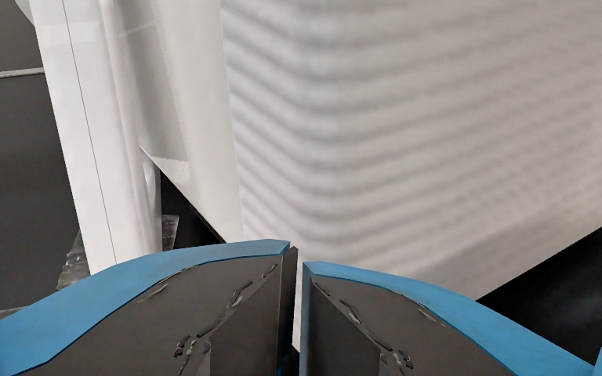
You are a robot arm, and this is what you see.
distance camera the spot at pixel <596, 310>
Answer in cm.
25
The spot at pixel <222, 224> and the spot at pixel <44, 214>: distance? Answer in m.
0.15
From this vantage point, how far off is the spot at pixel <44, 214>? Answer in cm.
31
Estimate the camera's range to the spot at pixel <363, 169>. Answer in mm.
138
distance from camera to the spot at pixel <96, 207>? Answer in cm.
20
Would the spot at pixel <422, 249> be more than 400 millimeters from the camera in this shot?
Nope.
